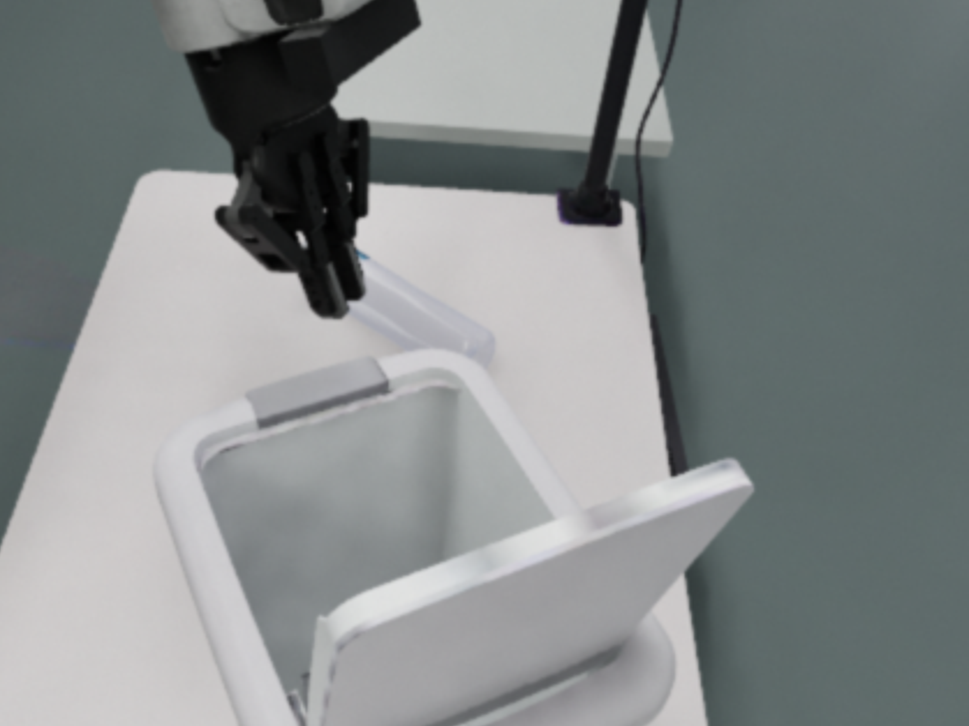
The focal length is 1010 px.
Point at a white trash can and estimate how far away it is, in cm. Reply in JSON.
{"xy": [475, 613], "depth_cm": 32.6}
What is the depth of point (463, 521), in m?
0.64
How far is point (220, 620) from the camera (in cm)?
46.6
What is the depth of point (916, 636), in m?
1.72
